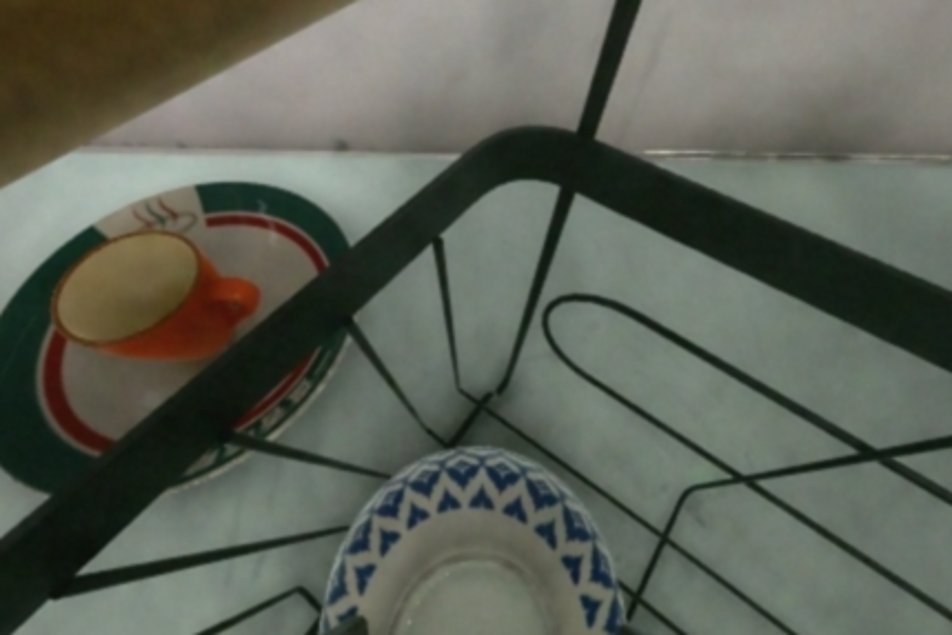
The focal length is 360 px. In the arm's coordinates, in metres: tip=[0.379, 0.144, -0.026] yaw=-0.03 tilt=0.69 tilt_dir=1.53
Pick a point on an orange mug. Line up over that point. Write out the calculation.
Orange mug: at (169, 307)
Going straight down, the gripper lands at: (493, 606)
Error right in the image ≈ -0.187 m
Error up in the image ≈ 0.129 m
Image right, in the arm's axes = (cos(yaw), sin(yaw)) = (cos(-0.03), sin(-0.03)) = (1.000, -0.030)
Image up, in the arm's axes = (-sin(yaw), cos(yaw)) = (0.030, 1.000)
Move = error right * image right + error up * image up = -0.187 * (1.000, -0.030) + 0.129 * (0.030, 1.000) = (-0.183, 0.135) m
New position = tip + move = (0.379, 0.144) + (-0.183, 0.135) = (0.196, 0.279) m
Length of the move = sqrt((-0.183)^2 + 0.135^2) = 0.227 m
Lined up to begin with (within 0.02 m)? 0.227 >= 0.02, so no
